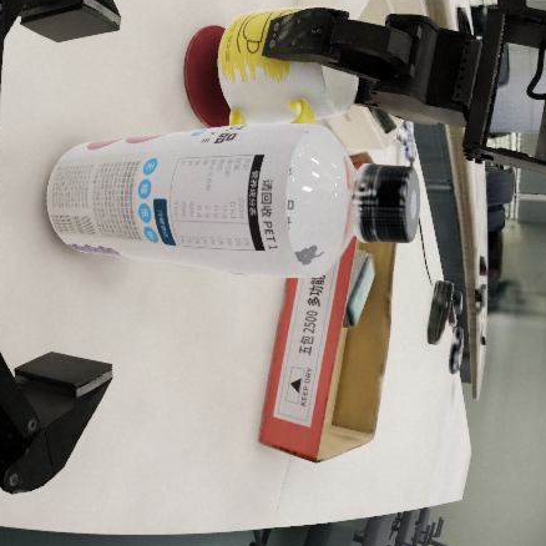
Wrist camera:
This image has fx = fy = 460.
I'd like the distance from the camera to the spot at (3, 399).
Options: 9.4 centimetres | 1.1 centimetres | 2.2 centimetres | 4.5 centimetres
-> 9.4 centimetres
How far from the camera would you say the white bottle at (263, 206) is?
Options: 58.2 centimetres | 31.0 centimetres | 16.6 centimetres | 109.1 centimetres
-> 16.6 centimetres
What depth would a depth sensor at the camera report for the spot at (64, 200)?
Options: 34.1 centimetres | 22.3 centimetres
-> 22.3 centimetres
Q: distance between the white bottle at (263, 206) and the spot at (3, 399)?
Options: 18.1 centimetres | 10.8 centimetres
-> 10.8 centimetres
